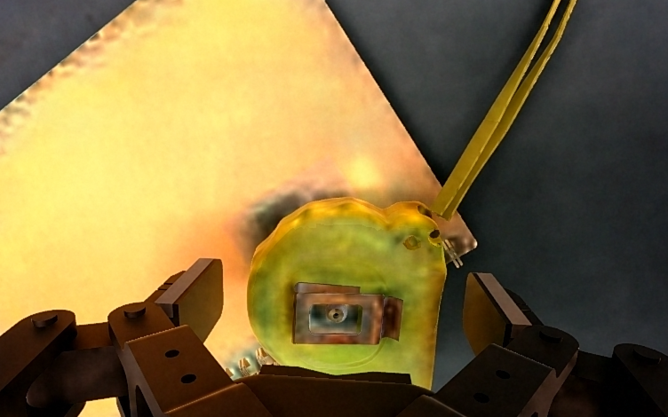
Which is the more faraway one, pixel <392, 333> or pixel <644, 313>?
pixel <644, 313>
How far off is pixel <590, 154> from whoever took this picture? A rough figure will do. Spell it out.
sixteen centimetres
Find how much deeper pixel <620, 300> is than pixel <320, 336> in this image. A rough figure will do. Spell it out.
five centimetres
